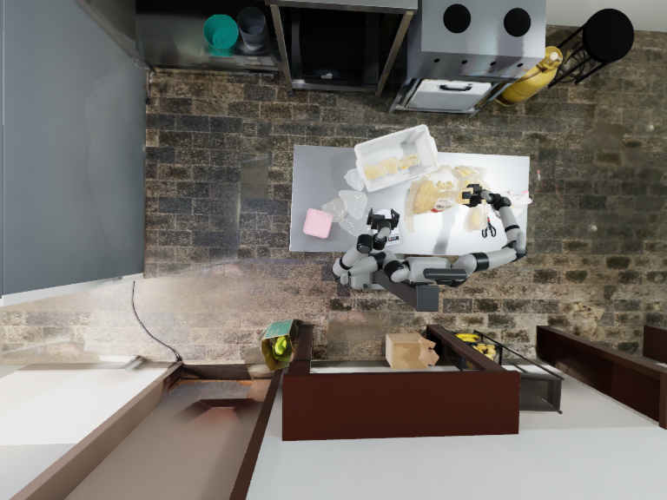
How far apart, point to point, are the clear plastic bag at x=353, y=199 and the large white plastic tub at x=423, y=147? No need to be exact.
Answer: roughly 0.5m
From where this photo was taken, how far away is the clear plastic bag at x=353, y=199? No need to be exact.
Answer: roughly 1.5m
Let me know the depth of the surface at x=420, y=436. No need to be exact.
Answer: roughly 1.5m
What's the range from the camera to the white oven door at x=465, y=98? No need to be exact.
Answer: roughly 2.1m
Need depth of the large white plastic tub at x=423, y=147 from the camera. No need to be exact.
Answer: roughly 1.5m
Depth reading at the surface at x=465, y=469? No need to be exact.
Answer: roughly 1.3m
Of the two, the surface at x=384, y=266 and the surface at x=352, y=134, which is closest to the camera?
Answer: the surface at x=384, y=266
Along the viewing direction, how far away is the surface at x=303, y=149? No need to be exact.
Answer: roughly 1.6m
